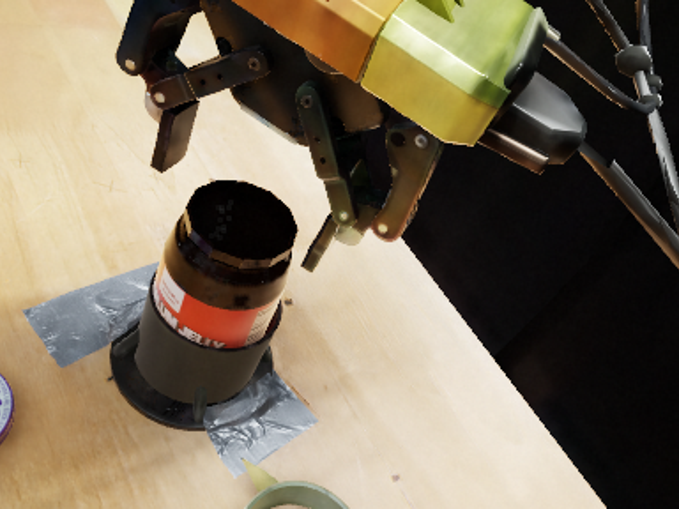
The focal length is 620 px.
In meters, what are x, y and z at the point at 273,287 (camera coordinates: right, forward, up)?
(-0.036, 0.339, -0.018)

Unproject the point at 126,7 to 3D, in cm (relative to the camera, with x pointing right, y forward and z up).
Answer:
(-22.8, 68.1, 26.5)

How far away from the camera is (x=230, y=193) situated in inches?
13.92

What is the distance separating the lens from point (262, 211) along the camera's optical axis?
0.353 metres

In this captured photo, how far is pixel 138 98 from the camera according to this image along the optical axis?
1.923ft

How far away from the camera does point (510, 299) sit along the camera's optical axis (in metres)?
0.772

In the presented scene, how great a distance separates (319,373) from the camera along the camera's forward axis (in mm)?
450

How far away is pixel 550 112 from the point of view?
15.2 centimetres

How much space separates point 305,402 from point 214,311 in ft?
0.418

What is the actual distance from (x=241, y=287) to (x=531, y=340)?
65.0 cm

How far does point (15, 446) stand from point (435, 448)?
265 mm

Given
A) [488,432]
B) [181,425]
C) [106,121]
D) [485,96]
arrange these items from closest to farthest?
1. [485,96]
2. [181,425]
3. [488,432]
4. [106,121]

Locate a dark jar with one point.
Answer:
(230, 278)

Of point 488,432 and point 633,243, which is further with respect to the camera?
point 633,243

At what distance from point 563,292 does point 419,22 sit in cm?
75.7

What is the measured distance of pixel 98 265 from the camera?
44.5 cm

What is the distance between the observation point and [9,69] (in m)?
0.548

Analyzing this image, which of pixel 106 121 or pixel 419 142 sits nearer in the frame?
pixel 419 142
